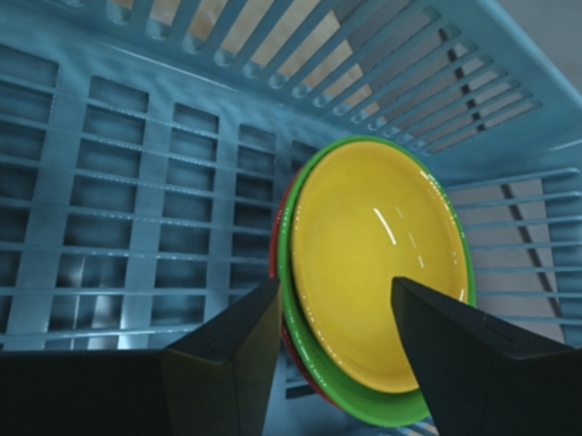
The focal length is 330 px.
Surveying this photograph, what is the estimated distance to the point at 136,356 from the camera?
36 millimetres

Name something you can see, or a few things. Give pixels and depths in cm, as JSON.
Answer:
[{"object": "blue dishrack", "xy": [74, 186], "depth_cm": 18.6}]

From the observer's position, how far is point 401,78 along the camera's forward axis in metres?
0.230

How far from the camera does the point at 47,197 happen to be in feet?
0.555

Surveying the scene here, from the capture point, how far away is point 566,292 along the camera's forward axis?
26.1 cm

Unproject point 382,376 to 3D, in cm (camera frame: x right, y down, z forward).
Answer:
(4.9, 8.5, 17.4)

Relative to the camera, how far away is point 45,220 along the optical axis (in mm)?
167

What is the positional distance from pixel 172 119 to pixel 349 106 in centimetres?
14.9

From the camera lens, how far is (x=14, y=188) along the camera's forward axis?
172mm

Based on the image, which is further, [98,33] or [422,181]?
[422,181]

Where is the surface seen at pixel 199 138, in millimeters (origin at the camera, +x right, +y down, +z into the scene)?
(-60, -53, 225)

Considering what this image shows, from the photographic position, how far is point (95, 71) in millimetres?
192

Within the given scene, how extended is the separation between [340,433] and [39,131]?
26.3cm

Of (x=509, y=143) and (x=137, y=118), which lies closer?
(x=137, y=118)

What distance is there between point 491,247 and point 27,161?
33.9 centimetres

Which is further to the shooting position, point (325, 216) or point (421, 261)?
point (421, 261)

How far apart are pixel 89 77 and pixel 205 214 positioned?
10.0 cm

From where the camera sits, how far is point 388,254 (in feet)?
0.811
